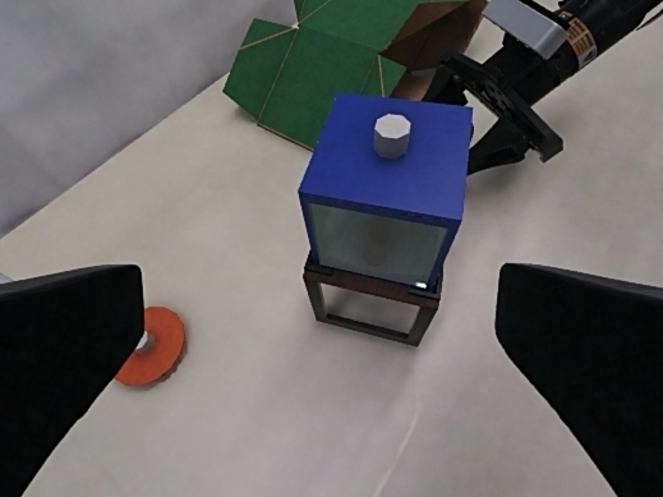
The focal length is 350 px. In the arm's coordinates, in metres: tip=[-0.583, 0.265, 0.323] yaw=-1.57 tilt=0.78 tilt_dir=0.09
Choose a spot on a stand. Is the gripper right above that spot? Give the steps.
Stand: at (414, 297)
Going straight down, the gripper lands at: (346, 403)
Offset right in the picture ~ 0.051 m
Offset up in the picture ~ 0.054 m
Picture right, in the arm's axes = (cos(yaw), sin(yaw)) = (cos(-1.57), sin(-1.57)) = (0.001, -1.000)
Picture up, in the arm's axes = (-sin(yaw), cos(yaw)) = (1.000, 0.001)
Move = offset right * picture right + offset up * picture up = 0.051 * (0.001, -1.000) + 0.054 * (1.000, 0.001) = (0.054, -0.051) m
New position = tip + move = (-0.583, 0.265) + (0.054, -0.051) = (-0.529, 0.214) m
Distance to move = sqrt(0.054**2 + (-0.051)**2) = 0.074 m
Lined up (within 0.02 m)? 0.074 >= 0.02, so no
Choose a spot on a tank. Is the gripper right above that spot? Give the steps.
Tank: at (403, 256)
Going straight down, the gripper lands at: (346, 403)
Offset right in the picture ~ 0.041 m
Offset up in the picture ~ 0.064 m
Picture right, in the arm's axes = (cos(yaw), sin(yaw)) = (cos(-1.57), sin(-1.57)) = (0.001, -1.000)
Picture up, in the arm's axes = (-sin(yaw), cos(yaw)) = (1.000, 0.001)
Move = offset right * picture right + offset up * picture up = 0.041 * (0.001, -1.000) + 0.064 * (1.000, 0.001) = (0.064, -0.041) m
New position = tip + move = (-0.583, 0.265) + (0.064, -0.041) = (-0.519, 0.224) m
Distance to move = sqrt(0.064**2 + (-0.041)**2) = 0.076 m
Lined up (within 0.02 m)? 0.076 >= 0.02, so no
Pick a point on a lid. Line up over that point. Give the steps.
Lid: at (372, 165)
Going straight down, the gripper lands at: (346, 403)
Offset right in the picture ~ 0.023 m
Offset up in the picture ~ 0.096 m
Picture right, in the arm's axes = (cos(yaw), sin(yaw)) = (cos(-1.57), sin(-1.57)) = (0.001, -1.000)
Picture up, in the arm's axes = (-sin(yaw), cos(yaw)) = (1.000, 0.001)
Move = offset right * picture right + offset up * picture up = 0.023 * (0.001, -1.000) + 0.096 * (1.000, 0.001) = (0.096, -0.023) m
New position = tip + move = (-0.583, 0.265) + (0.096, -0.023) = (-0.487, 0.242) m
Distance to move = sqrt(0.096**2 + (-0.023)**2) = 0.099 m
Lined up before the move (within 0.02 m)? 0.099 >= 0.02, so no
